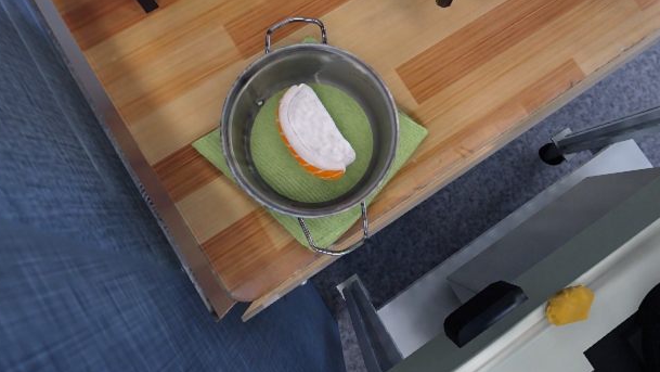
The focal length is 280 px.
- Is the silver metal pot at pixel (266, 77) out past 4 in from the camera? (yes/no)
- yes
- What distance is the toy sushi at pixel (307, 130) from the camera at (inches)? A rough figure will do.
- Close to 6 in.
- What's nearer the camera in this picture, pixel (645, 92) or pixel (326, 163)?
- It looks like pixel (326, 163) is nearer.
- is pixel (654, 305) more distant from the lens than pixel (650, 169)
(yes/no)
- no
- Is pixel (251, 188) nearer the camera than pixel (465, 226), or is it the reverse?
- Looks like pixel (251, 188).
- Is the separation between pixel (528, 139) and the camera under 50 in? (yes/no)
- yes
- Pixel (654, 305) from the silver metal pot at pixel (266, 77), distance (inches)? A rough figure will do.
- That's roughly 11 in.
- How far would I have to move to get from pixel (650, 169) to the toy sushi at pixel (307, 130) in a straight line (inches)? A rough figure will do.
- About 23 in.
